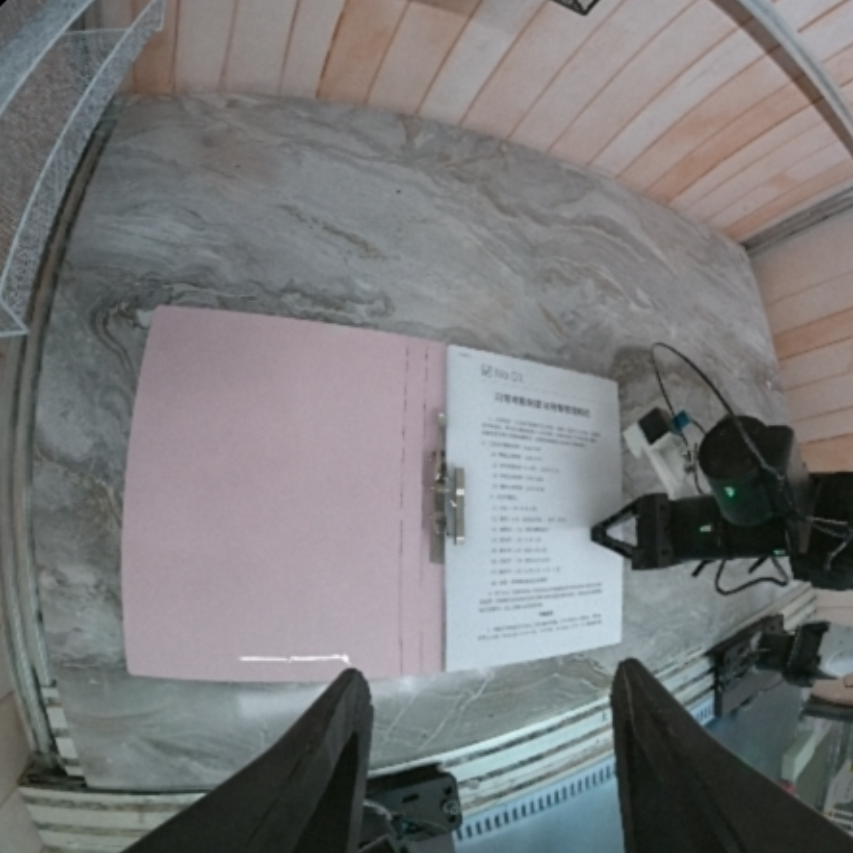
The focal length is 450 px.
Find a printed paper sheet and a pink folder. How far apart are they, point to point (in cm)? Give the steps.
Printed paper sheet: pixel (515, 547), depth ≈ 41.4 cm
Pink folder: pixel (237, 557), depth ≈ 31.1 cm
Gap across the image ≈ 22.0 cm
Depth gap = 41.4 - 31.1 = 10.3 cm
Total distance = sqrt(gap across the image^2 + depth gap^2) = sqrt(22.0^2 + 10.3^2) = 24.3 cm
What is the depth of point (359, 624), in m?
0.346
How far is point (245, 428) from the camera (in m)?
0.327
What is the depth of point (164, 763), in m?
0.252
